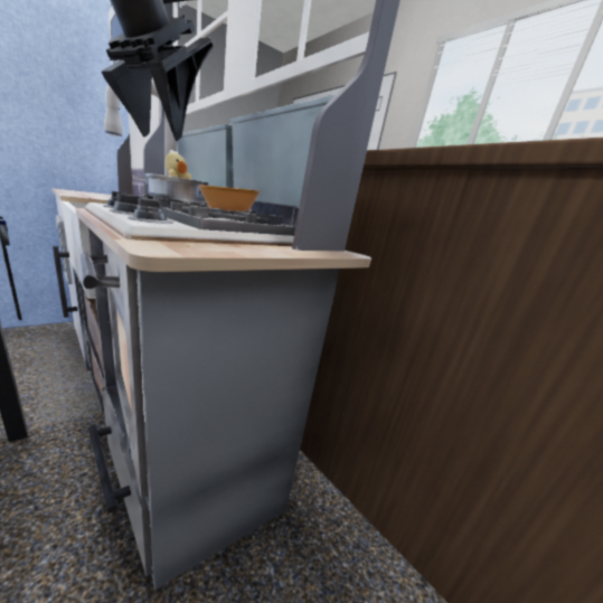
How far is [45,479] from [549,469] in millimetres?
859

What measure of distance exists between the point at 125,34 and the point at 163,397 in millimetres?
432

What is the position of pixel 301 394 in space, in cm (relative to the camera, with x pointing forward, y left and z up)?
(47.7, 0.6, -15.8)

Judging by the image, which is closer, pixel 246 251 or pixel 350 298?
pixel 246 251

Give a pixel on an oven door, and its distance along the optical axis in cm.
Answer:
(130, 333), 28.3 cm

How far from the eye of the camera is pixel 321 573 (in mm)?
477

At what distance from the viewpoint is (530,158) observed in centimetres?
39.4

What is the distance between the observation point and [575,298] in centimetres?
37.7

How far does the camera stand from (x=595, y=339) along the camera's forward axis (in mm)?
365

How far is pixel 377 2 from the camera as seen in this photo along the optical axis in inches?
14.09

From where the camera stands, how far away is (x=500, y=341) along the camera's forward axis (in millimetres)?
427

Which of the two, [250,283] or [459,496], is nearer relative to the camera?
[250,283]

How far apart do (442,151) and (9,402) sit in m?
0.932

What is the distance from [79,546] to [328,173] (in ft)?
2.289

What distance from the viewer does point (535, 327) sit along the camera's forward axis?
402 mm

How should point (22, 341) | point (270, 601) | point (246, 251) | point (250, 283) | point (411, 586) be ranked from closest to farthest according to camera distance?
point (246, 251) → point (250, 283) → point (270, 601) → point (411, 586) → point (22, 341)

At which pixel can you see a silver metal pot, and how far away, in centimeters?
[157, 181], 44.6 centimeters

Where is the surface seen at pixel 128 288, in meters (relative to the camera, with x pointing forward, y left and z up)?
(0.270, 0.167, 0.009)

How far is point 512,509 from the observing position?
41.6 cm
